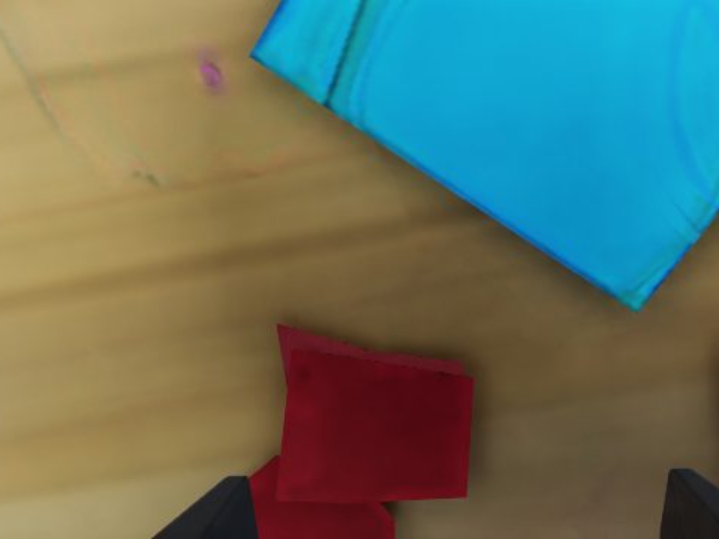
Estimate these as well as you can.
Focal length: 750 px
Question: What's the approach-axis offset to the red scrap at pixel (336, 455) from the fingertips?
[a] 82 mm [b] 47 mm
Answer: b

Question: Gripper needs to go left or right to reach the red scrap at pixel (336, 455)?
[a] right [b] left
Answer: b

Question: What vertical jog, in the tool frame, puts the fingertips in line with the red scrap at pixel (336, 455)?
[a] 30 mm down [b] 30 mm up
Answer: a

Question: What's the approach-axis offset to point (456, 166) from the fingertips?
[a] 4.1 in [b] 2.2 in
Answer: b

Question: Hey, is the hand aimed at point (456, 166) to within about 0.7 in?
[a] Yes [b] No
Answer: b

